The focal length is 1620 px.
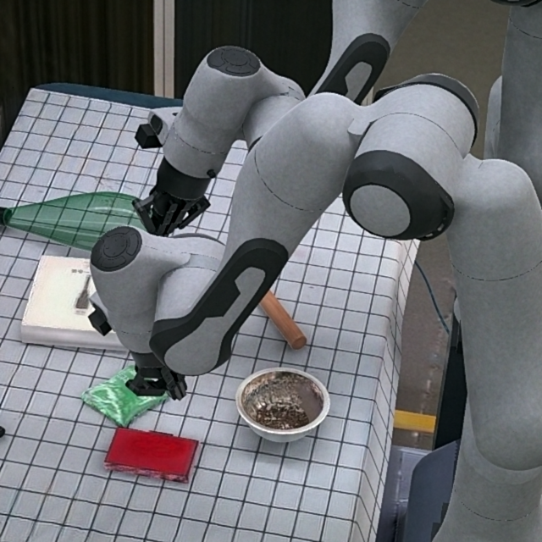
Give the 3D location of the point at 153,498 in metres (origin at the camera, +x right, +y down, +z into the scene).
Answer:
(-0.160, 0.311, 2.208)

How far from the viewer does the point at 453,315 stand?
2.53m

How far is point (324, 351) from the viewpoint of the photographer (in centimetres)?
244.8

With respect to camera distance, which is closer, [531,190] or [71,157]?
[531,190]

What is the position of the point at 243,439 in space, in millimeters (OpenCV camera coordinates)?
(-39, 239, 2301)

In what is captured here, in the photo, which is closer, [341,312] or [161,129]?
[161,129]

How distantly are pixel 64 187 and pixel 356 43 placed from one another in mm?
818

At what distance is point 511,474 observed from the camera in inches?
76.70

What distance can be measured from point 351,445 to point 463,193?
677 millimetres

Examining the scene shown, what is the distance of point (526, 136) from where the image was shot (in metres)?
2.19

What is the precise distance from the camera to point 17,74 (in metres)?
3.07

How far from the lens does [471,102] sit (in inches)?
69.98

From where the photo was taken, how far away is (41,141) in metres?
2.83

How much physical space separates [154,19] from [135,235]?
4.394 ft

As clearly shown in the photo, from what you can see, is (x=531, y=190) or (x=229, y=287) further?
(x=229, y=287)

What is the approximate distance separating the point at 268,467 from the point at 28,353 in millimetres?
421

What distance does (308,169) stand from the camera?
69.58 inches
